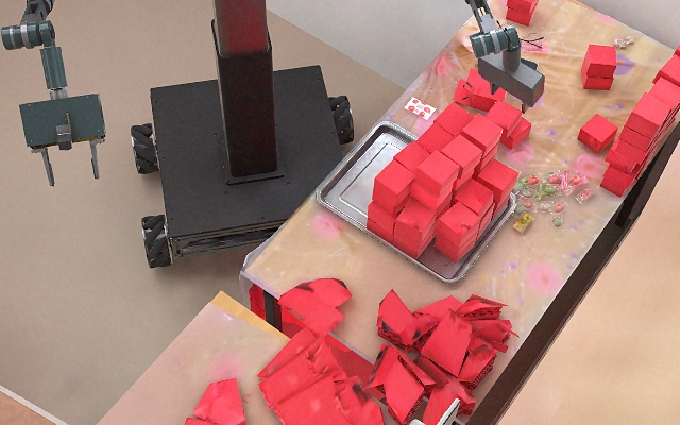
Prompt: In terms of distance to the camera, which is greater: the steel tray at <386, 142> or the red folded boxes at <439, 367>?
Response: the steel tray

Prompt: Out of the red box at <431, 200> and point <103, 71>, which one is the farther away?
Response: point <103, 71>

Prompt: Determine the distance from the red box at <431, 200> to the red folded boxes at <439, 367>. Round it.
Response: 36 centimeters

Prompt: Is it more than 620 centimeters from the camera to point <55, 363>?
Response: no

